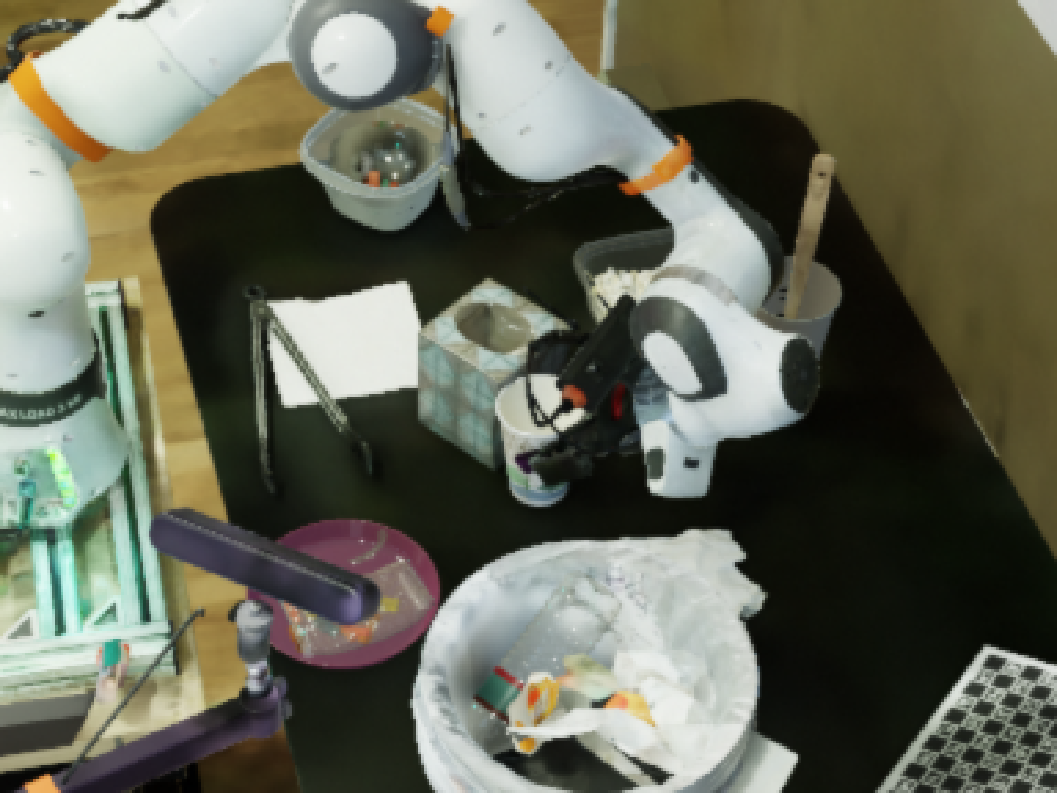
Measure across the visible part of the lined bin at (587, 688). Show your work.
Real span ~ 27.3 cm
Edges: (418, 673), (756, 704)
Span in pixels = sqrt((756 - 418)**2 + (704 - 673)**2) = 339 px
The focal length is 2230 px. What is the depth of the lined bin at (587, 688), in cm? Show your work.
Depth = focal length * real span / span in pixels = 2230 * 27.3 / 339 = 179.6 cm
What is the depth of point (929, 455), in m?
2.384
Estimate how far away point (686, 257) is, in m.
2.018
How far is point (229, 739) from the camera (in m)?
1.601
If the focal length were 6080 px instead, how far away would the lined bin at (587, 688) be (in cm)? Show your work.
Depth = focal length * real span / span in pixels = 6080 * 27.3 / 339 = 489.6 cm
